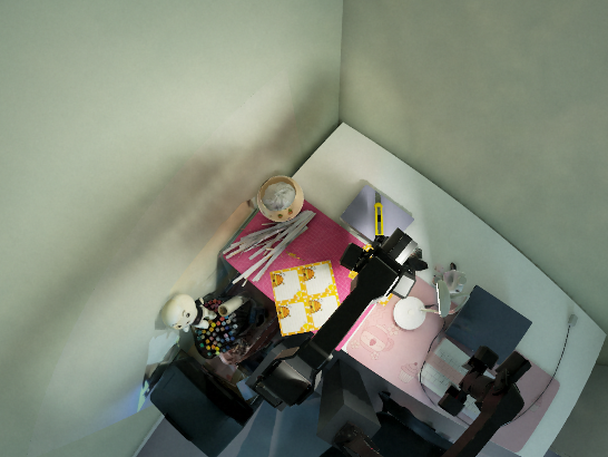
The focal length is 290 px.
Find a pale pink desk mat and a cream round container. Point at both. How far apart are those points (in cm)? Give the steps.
Pale pink desk mat: at (393, 361), depth: about 78.3 cm
Cream round container: at (290, 210), depth: about 80.2 cm
Gap in the image plane: about 53.3 cm
Depth gap = 80.2 - 78.3 = 1.9 cm
Total distance = sqrt(gap in the image plane^2 + depth gap^2) = sqrt(53.3^2 + 1.9^2) = 53.3 cm
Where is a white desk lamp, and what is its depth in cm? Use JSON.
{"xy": [405, 310], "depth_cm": 80.0}
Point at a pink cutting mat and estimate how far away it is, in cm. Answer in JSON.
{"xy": [329, 244], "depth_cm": 86.7}
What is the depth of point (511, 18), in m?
0.340
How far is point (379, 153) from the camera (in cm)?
95.6
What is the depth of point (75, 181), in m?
0.280
